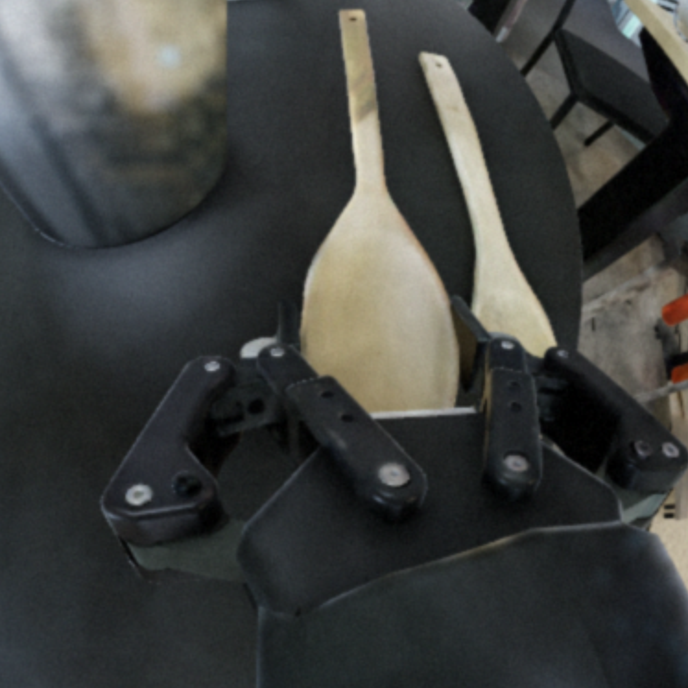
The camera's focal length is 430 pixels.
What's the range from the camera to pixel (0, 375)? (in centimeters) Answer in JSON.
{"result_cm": 16.6}
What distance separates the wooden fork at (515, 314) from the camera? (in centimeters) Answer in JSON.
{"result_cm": 22.8}
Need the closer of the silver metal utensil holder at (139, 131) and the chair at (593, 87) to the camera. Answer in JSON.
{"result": "silver metal utensil holder"}
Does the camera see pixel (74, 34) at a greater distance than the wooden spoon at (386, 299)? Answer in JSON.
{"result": false}
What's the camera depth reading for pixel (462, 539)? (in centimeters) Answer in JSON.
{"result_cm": 7.0}
